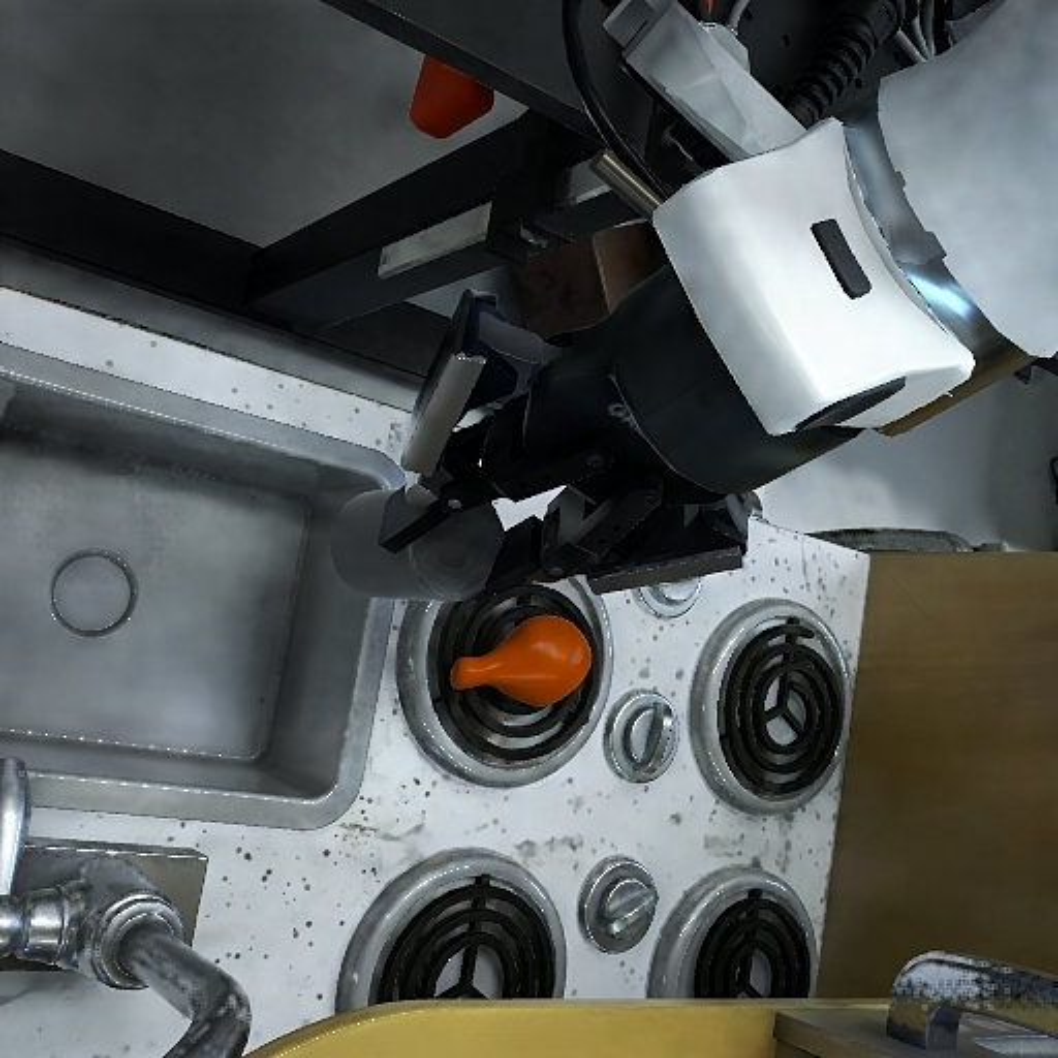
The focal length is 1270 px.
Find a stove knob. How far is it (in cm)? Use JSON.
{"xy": [647, 730], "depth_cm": 71.5}
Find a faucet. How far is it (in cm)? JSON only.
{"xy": [226, 1009], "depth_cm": 39.8}
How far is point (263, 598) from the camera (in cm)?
66.4
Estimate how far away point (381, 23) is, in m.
0.481
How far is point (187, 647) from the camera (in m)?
0.640
